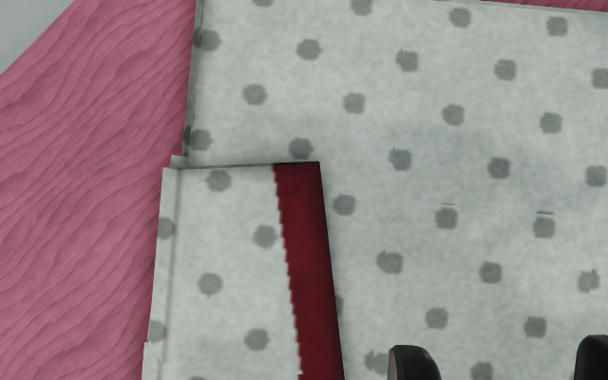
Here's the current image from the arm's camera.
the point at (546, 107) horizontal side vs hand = Right
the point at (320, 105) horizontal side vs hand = Left
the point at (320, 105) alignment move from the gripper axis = 3 centimeters to the left and 3 centimeters up
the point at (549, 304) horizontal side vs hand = Right
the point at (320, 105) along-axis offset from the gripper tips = 12 centimeters
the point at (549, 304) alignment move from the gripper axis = 6 centimeters to the right and 4 centimeters down
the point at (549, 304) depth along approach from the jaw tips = 9 centimeters
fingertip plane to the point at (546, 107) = 11 centimeters
